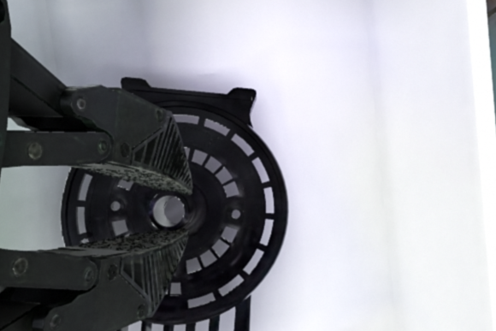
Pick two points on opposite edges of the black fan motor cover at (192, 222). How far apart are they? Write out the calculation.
True size: about 11.3 cm
Edge pixels: (59, 210), (286, 231)
Apparent size = sqrt((286 - 59)^2 + (231 - 210)^2) = 228 px
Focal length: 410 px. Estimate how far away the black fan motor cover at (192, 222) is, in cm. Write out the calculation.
Depth = focal length * true size / apparent size = 410 * 11.3 / 228 = 20.3 cm
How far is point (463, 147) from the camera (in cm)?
16.9
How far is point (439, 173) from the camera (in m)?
0.190
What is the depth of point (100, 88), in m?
0.121
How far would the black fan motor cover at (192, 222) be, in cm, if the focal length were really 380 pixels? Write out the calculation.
Depth = focal length * true size / apparent size = 380 * 11.3 / 228 = 18.8 cm
